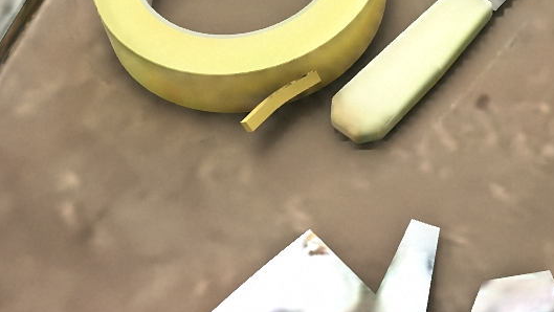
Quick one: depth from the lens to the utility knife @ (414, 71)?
33.0 cm
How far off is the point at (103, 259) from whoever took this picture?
31.7 cm
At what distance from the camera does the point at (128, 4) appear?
34.4 cm
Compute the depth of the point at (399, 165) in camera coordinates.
32.2 cm
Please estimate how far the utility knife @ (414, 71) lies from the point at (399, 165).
3.5 cm
